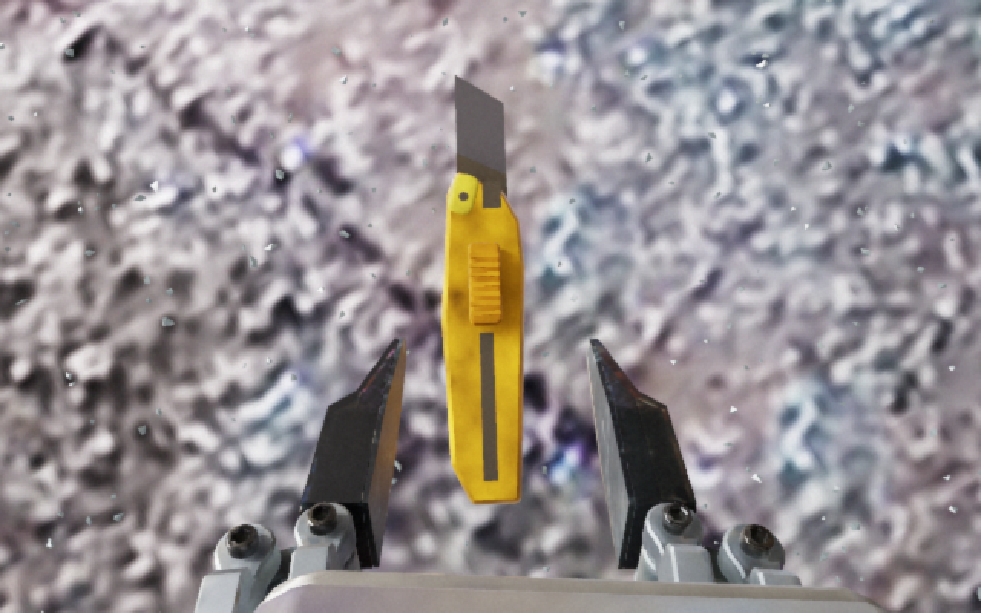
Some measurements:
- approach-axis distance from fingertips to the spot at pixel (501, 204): 5.4 centimetres
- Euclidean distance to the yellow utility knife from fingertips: 3.1 centimetres
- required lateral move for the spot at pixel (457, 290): left
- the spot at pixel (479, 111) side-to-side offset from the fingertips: 0.5 centimetres to the left
